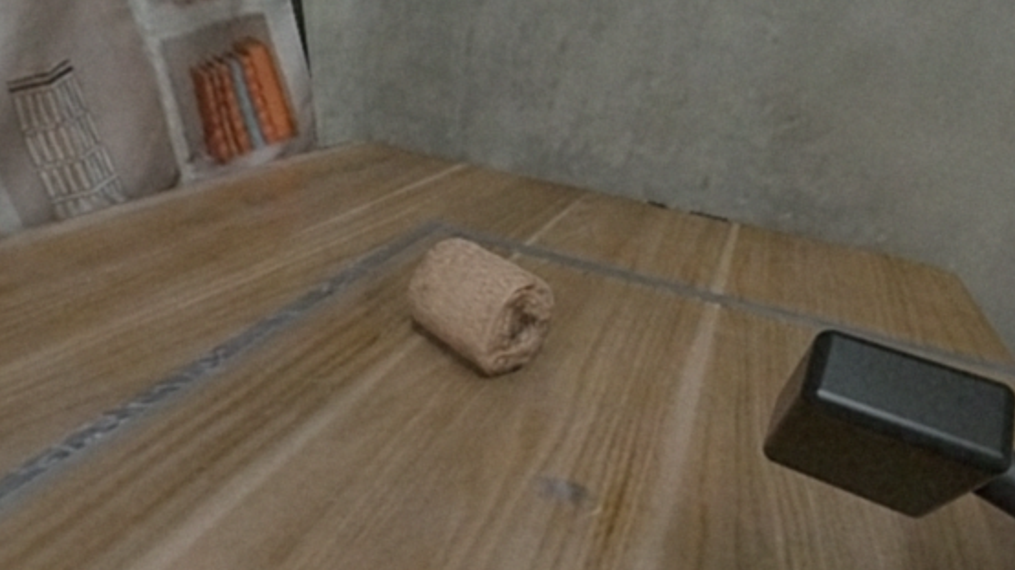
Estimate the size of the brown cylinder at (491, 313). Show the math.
Actual size ≈ 9.1 cm
Edge pixels: (414, 271), (542, 341)
Apparent size = √((542 − 414)² + (341 − 271)²) = 146 px
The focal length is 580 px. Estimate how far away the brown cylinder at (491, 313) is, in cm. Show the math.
Distance = focal length × actual size / apparent size = 580 × 9.1 / 146 = 36.2 cm
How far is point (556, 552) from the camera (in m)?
0.249
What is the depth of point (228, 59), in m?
0.647
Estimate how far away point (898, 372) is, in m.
0.133
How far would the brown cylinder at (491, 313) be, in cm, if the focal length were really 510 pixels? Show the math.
Distance = focal length × actual size / apparent size = 510 × 9.1 / 146 = 31.8 cm
